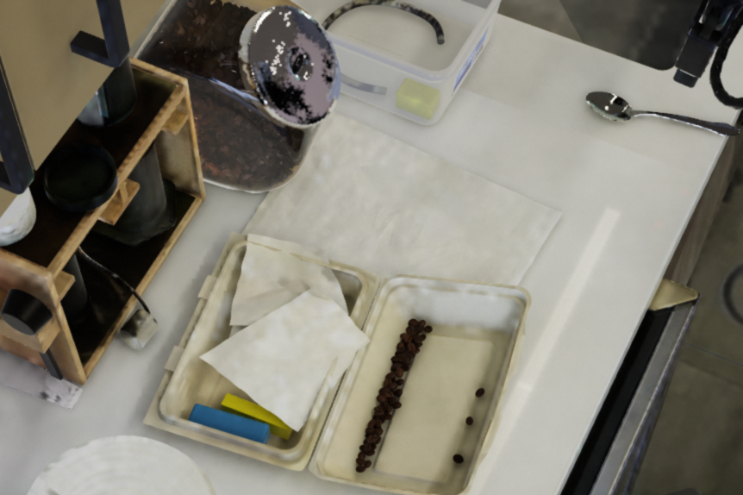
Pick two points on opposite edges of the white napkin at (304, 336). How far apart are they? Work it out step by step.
True size ~ 14.3 cm
Edges: (237, 284), (346, 369)
Size in pixels = sqrt((346 - 237)**2 + (369 - 284)**2) = 138 px
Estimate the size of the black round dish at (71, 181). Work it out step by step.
True size ~ 6.8 cm
Edges: (44, 189), (115, 165)
Size in pixels = sqrt((115 - 44)**2 + (189 - 165)**2) = 75 px
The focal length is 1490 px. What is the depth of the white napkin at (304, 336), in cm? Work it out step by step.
Depth = focal length * true size / size in pixels = 1490 * 14.3 / 138 = 154.4 cm
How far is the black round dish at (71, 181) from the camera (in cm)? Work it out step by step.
Depth = focal length * true size / size in pixels = 1490 * 6.8 / 75 = 135.1 cm
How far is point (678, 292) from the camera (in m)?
1.576
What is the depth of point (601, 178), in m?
1.606
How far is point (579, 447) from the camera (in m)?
1.440
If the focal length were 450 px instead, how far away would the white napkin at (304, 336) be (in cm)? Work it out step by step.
Depth = focal length * true size / size in pixels = 450 * 14.3 / 138 = 46.6 cm
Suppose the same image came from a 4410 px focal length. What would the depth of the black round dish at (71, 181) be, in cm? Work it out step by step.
Depth = focal length * true size / size in pixels = 4410 * 6.8 / 75 = 399.8 cm
